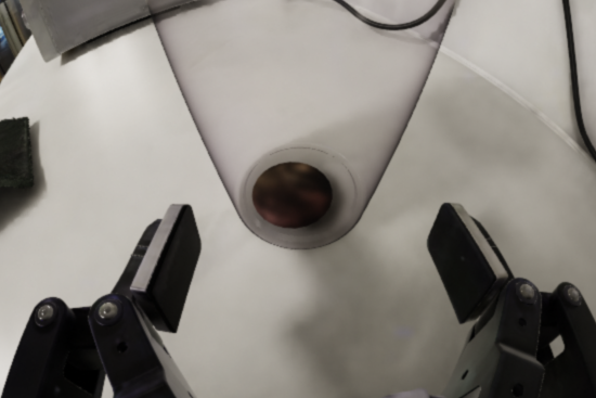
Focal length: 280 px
gripper-frame in-plane gripper move to the point at <204, 246>: left: 5.2 centimetres and down: 3.7 centimetres
end effector to the point at <500, 190> axial: 3.6 centimetres
jaw tips to the point at <428, 210> forward along the approach axis: 2.7 centimetres
Cam-frame gripper up/down to face the point at <428, 210>: down
the point at <204, 246> observed depth: 13.4 centimetres
